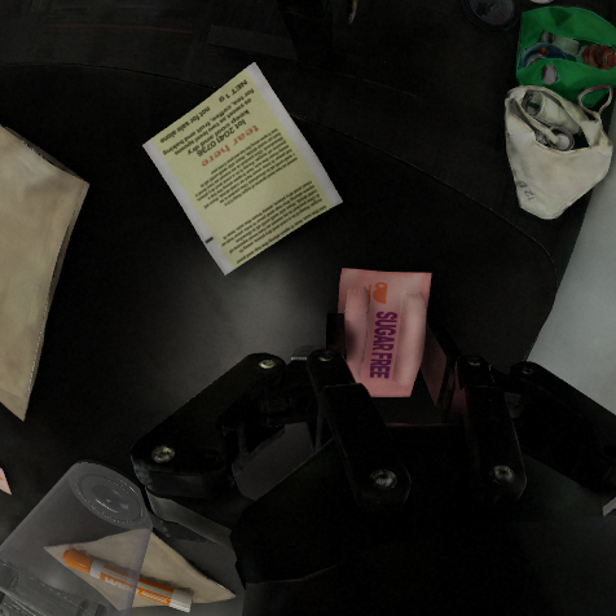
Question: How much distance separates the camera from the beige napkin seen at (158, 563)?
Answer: 0.260 meters

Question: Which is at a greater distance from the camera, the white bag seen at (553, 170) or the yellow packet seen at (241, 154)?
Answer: The white bag

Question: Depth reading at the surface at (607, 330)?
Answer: 0.785 meters

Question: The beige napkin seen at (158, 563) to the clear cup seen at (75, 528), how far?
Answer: 0.130 meters

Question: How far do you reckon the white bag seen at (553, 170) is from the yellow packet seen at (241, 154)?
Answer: 1.049 meters

